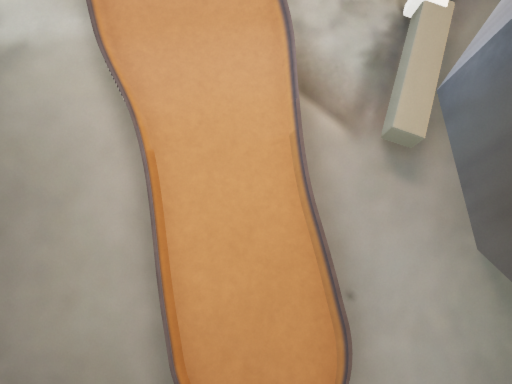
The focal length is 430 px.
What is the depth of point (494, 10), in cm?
19.7
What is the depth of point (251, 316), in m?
0.14
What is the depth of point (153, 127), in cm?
15.8
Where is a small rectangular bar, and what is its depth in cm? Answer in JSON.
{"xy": [426, 15], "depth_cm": 17.9}
